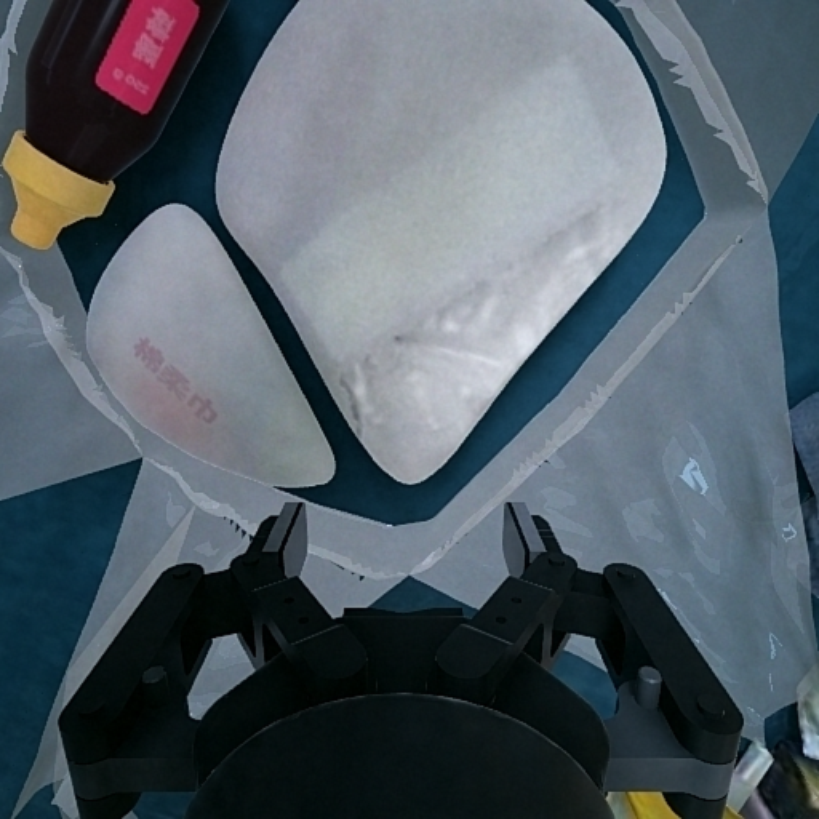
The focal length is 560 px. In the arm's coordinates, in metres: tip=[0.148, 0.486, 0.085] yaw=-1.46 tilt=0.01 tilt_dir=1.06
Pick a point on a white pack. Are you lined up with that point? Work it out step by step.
White pack: at (461, 114)
Going straight down, the gripper lands at: (406, 445)
Gap right in the image ≈ 0.024 m
Gap up in the image ≈ 0.154 m
Image right, in the arm's axes = (cos(yaw), sin(yaw)) = (cos(-1.46), sin(-1.46)) = (0.111, -0.994)
Image up, in the arm's axes = (-sin(yaw), cos(yaw)) = (0.994, 0.111)
Move = gap right * image right + gap up * image up = 0.024 * (0.111, -0.994) + 0.154 * (0.994, 0.111) = (0.156, -0.007) m
New position = tip + move = (0.148, 0.486) + (0.156, -0.007) = (0.304, 0.479) m
Distance to move = sqrt(0.156^2 + (-0.007)^2) = 0.156 m
Lined up (within 0.02 m)? 0.156 >= 0.02, so no
